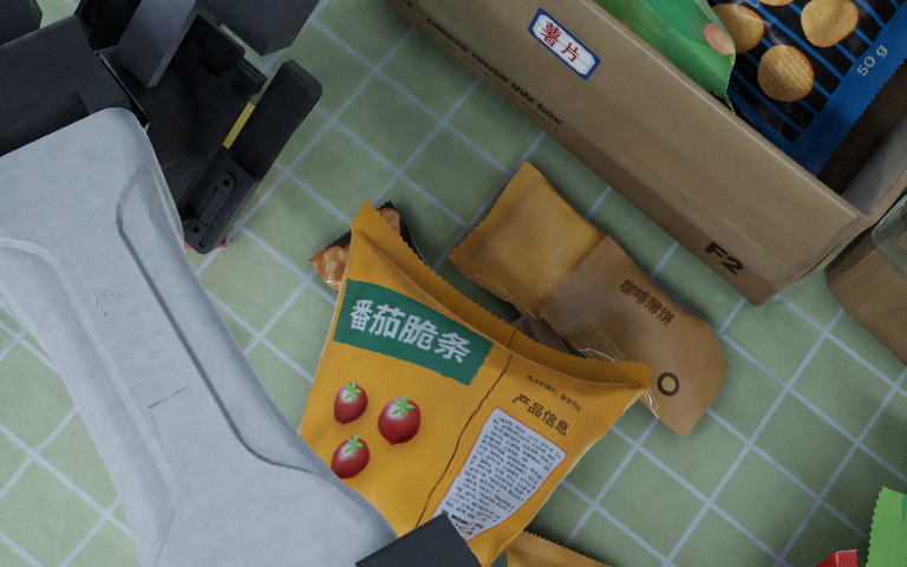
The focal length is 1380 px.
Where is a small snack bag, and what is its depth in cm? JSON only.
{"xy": [514, 245], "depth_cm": 74.2}
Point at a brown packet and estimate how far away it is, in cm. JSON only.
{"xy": [606, 324], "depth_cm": 73.1}
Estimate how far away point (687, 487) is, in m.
0.730
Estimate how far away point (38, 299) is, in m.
0.395
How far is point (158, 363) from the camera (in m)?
0.377
